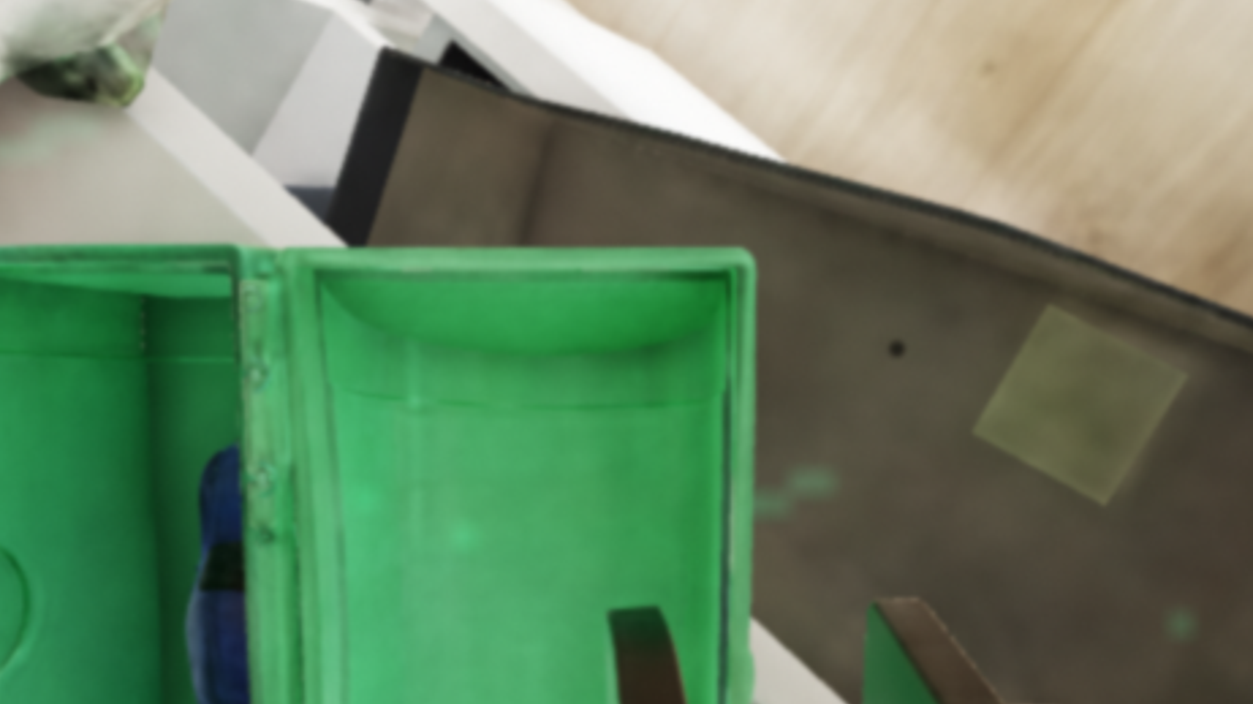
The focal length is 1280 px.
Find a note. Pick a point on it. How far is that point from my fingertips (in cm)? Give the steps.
Where the fingertips would meet: at (763, 670), depth ≈ 16.9 cm
Note: at (1069, 409), depth ≈ 40.3 cm
Forward = object depth − fingertip depth = 40.3 − 16.9 = 23.4 cm
Right of the fingertips ≈ 12.7 cm
Down from the fingertips ≈ -4.8 cm
Total distance = √(forward² + right² + down²) = √(23.4² + 12.7² + (-4.8)²) = 27.1 cm
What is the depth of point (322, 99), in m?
0.499
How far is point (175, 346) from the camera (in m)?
0.282
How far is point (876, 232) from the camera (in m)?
0.421
